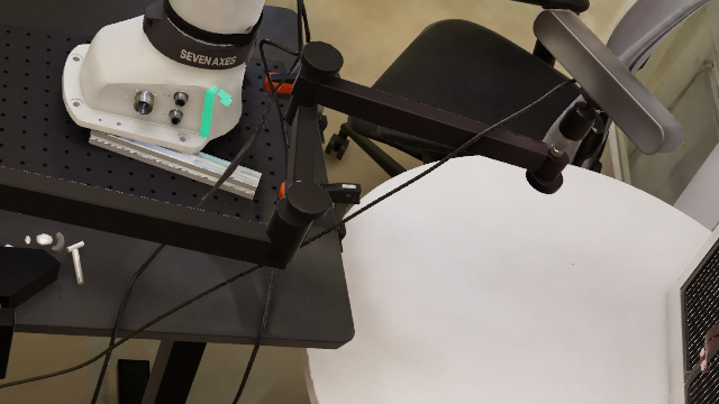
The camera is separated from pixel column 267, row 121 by 1.64 meters.
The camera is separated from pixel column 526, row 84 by 2.76 meters.
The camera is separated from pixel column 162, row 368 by 1.93 meters.
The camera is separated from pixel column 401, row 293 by 1.89 meters.
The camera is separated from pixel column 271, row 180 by 1.57 meters.
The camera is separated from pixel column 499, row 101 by 2.70 meters.
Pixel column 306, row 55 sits 1.12 meters from the camera.
